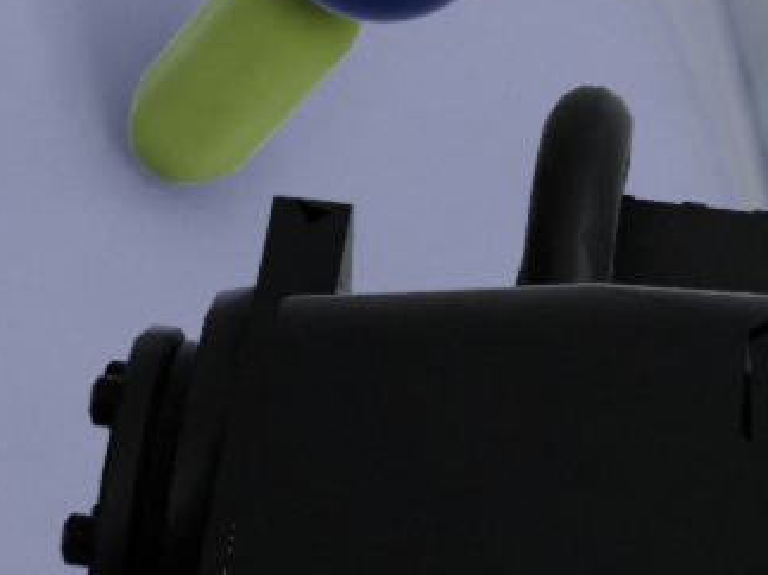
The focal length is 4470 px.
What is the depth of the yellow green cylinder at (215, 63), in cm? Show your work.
Real size ≈ 2.1 cm
Edges: (179, 31), (282, 121)
Size in pixels = √((282 - 179)² + (121 - 31)²) = 137 px
Distance from the camera = focal length × real size / size in pixels = 4470 × 2.1 / 137 = 68.5 cm
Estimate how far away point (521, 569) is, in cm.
25.0
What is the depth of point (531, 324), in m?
0.26
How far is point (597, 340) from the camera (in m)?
0.26
